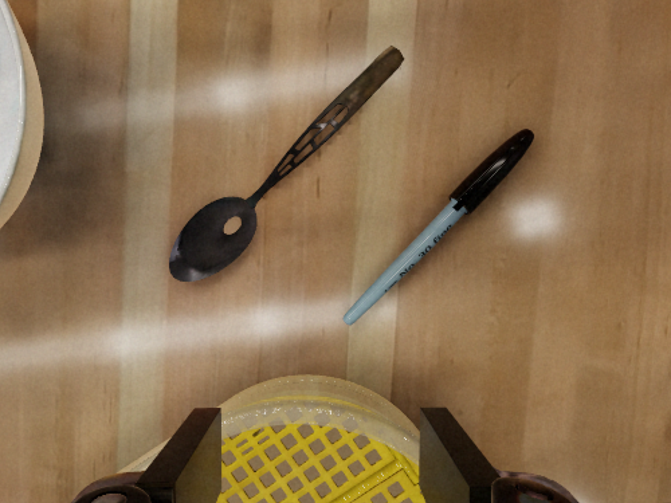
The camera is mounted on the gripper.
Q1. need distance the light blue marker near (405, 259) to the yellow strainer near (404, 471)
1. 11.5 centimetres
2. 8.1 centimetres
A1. 1

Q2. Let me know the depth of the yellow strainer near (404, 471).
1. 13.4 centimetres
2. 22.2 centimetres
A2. 2

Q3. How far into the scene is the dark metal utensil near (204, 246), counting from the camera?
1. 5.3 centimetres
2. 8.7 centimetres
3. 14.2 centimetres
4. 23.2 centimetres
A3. 4

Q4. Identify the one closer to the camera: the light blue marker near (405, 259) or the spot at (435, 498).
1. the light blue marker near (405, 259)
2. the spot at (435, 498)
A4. 2

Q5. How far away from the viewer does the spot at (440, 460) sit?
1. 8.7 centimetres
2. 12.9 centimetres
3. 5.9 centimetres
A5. 1

